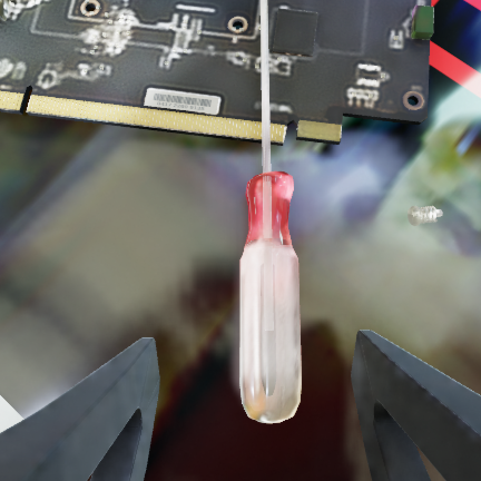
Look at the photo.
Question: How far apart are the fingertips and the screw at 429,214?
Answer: The gap is 57 millimeters.

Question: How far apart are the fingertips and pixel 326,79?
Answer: The gap is 77 millimeters.

